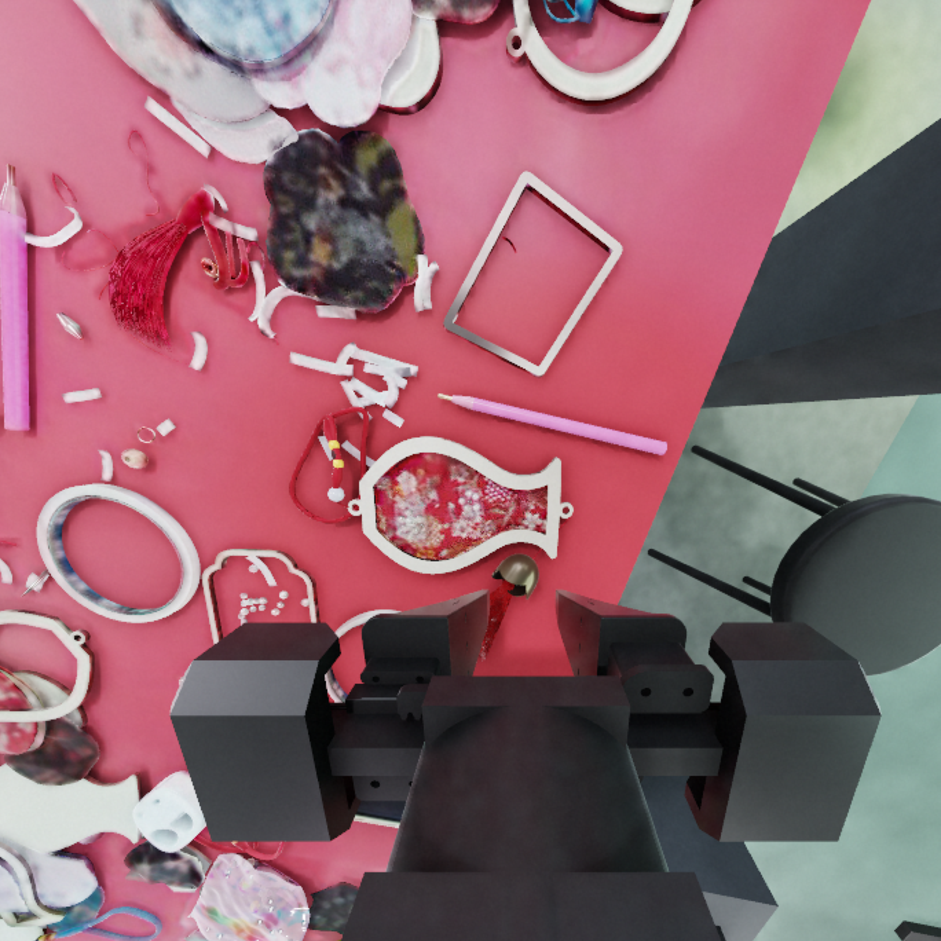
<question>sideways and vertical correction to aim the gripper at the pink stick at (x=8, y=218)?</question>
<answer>left: 9.7 inches, up: 7.2 inches</answer>
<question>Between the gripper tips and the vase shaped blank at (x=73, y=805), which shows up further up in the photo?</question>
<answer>the gripper tips</answer>
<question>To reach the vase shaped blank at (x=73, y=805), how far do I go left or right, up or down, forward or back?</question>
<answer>left: 13.6 inches, down: 7.7 inches, forward: 1.2 inches</answer>
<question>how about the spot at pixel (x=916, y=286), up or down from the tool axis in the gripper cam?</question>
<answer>up</answer>
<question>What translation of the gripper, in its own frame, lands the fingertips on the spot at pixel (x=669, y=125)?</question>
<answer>right: 2.7 inches, up: 8.9 inches, forward: 1.7 inches</answer>
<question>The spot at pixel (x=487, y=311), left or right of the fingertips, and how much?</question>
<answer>left: 0.7 inches</answer>
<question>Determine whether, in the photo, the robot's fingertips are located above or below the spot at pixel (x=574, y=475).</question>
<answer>below</answer>
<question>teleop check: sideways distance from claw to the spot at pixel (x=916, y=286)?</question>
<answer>right: 9.8 inches</answer>
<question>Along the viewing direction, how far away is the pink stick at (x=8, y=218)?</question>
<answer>6.7 inches</answer>
